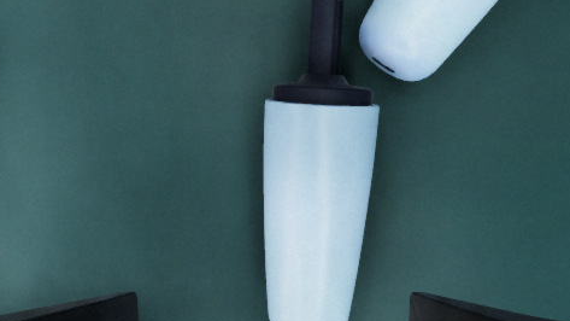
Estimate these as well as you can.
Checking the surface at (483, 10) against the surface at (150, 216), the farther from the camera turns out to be the surface at (150, 216).
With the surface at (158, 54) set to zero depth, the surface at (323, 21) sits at -30 mm.
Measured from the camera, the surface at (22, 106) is 166 mm away.
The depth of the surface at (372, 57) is 139 mm.
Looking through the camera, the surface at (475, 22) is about 131 mm away.
